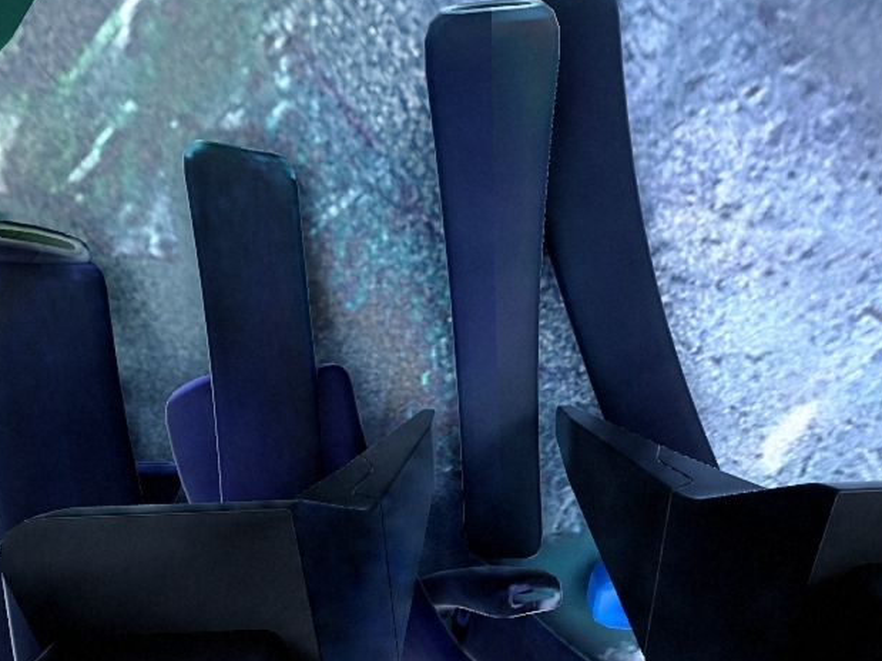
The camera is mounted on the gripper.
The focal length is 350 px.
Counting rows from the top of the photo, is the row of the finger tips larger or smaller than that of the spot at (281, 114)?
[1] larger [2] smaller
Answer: [1] larger
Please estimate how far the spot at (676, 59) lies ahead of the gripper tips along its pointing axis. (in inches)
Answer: 0.3 inches
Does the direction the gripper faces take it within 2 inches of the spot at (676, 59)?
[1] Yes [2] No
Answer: [2] No
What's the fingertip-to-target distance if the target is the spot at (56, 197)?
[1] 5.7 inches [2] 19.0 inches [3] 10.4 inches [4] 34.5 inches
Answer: [1] 5.7 inches
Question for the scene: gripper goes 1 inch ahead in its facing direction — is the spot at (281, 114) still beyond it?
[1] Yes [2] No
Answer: [2] No
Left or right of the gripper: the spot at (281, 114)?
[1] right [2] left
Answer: [2] left
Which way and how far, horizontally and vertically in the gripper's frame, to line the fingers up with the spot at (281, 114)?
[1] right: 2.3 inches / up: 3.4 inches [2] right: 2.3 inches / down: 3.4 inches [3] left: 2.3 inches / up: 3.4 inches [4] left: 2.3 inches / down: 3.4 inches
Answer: [3] left: 2.3 inches / up: 3.4 inches
